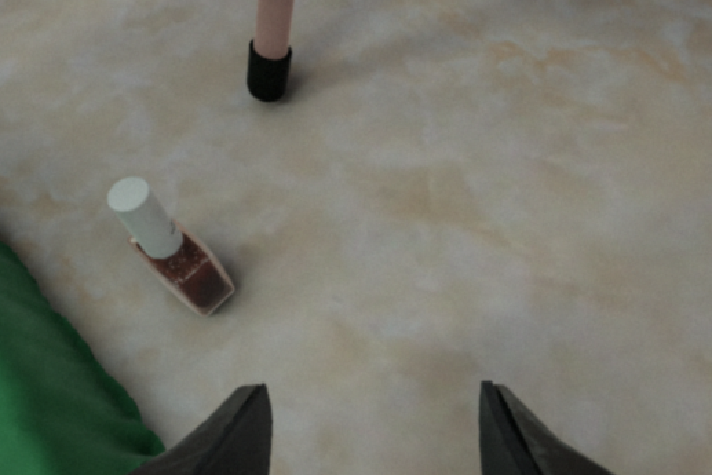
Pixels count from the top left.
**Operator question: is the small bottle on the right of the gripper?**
no

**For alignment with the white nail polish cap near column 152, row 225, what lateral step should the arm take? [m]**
0.084 left

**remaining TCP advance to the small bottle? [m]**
0.109

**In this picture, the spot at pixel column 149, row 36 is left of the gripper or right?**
left

